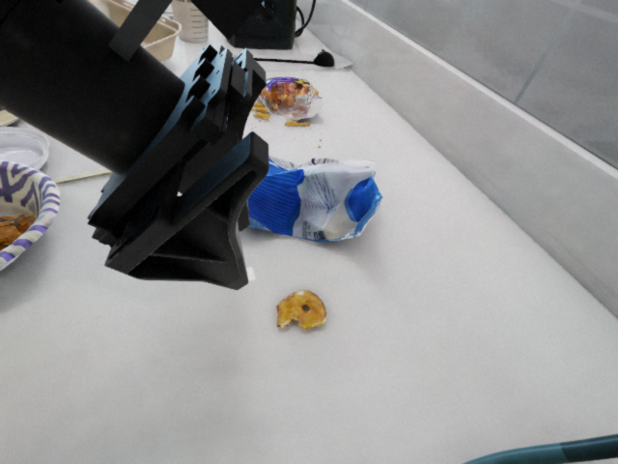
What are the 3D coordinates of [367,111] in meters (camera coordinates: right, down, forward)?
(0.102, -0.211, 0.565)

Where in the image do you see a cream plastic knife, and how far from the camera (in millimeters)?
(84,176), 346 millimeters

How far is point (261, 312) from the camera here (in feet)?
0.88

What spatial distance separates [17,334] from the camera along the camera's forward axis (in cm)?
22.9

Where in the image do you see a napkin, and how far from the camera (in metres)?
[271,66], 0.643 metres

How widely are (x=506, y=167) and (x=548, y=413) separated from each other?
27.6cm

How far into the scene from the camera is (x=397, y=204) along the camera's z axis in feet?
1.29

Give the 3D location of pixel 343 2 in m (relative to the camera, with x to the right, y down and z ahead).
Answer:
(0.073, -0.488, 0.685)

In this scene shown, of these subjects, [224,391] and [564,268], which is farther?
[564,268]

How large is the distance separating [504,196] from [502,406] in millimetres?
264

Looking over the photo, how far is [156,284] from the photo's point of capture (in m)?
0.27

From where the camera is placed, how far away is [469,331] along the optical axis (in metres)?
0.28

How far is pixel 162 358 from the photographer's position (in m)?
0.23

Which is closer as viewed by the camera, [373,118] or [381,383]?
[381,383]

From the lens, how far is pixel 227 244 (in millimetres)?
184

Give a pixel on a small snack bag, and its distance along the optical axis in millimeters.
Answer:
[314, 105], 483 millimeters

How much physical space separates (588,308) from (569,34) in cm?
28.0

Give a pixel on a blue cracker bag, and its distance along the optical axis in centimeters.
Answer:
(350, 189), 32.4 centimeters

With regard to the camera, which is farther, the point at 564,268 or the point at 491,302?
the point at 564,268

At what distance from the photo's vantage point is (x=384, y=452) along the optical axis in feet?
0.69

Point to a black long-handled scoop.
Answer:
[328,62]

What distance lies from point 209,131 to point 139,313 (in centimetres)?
18.7
